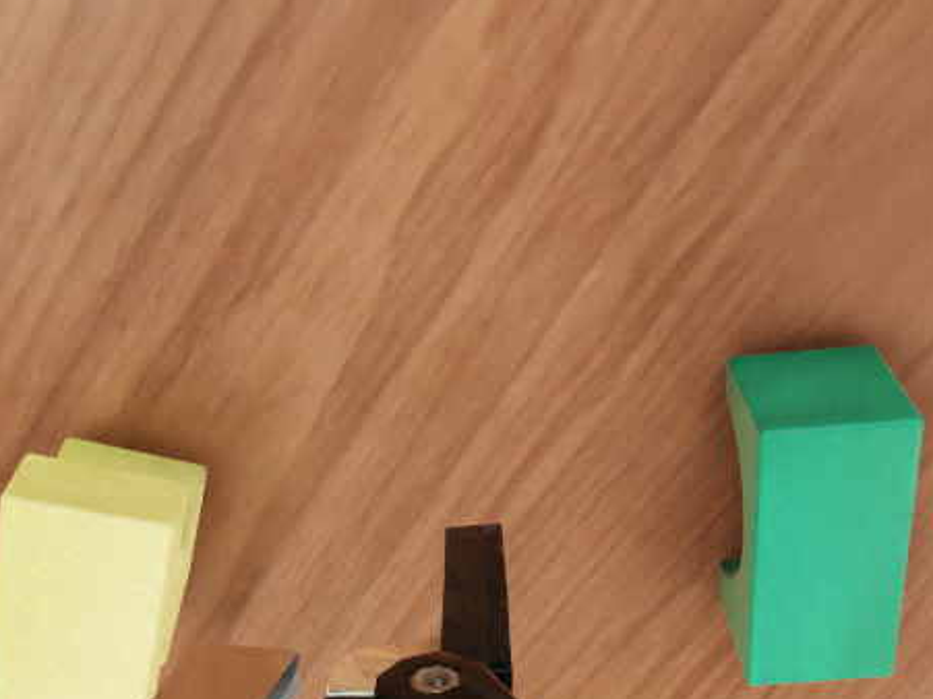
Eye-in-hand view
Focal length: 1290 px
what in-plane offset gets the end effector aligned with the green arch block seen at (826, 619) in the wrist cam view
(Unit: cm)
3.5 centimeters right, then 4.2 centimeters down
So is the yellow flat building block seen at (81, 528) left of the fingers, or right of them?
left
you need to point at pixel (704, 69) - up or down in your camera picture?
up
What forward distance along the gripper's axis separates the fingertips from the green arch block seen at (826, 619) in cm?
about 6.8 centimeters
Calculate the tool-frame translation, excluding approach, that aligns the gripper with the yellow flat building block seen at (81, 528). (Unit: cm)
9.8 centimeters left, then 1.2 centimeters down
